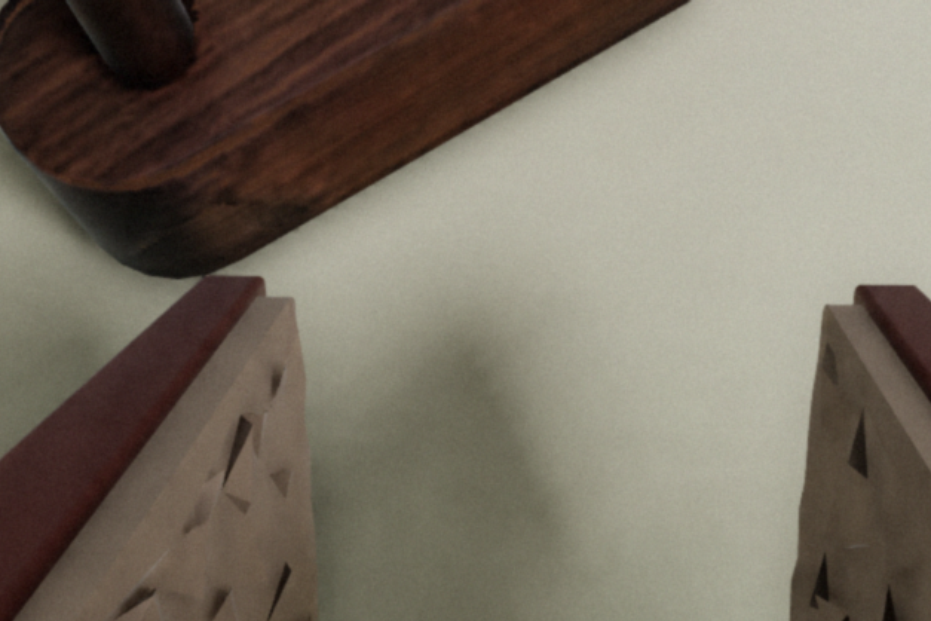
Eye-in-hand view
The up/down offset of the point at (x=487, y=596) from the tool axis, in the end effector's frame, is 2.6 centimeters down.
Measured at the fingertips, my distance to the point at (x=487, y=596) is 3.8 centimeters.
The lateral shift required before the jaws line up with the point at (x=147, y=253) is 3.8 centimeters left.
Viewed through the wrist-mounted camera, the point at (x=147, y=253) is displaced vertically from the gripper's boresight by 0.1 centimeters up.
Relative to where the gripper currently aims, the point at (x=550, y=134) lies 0.1 centimeters left and 0.9 centimeters up.
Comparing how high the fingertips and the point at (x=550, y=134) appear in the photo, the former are lower.
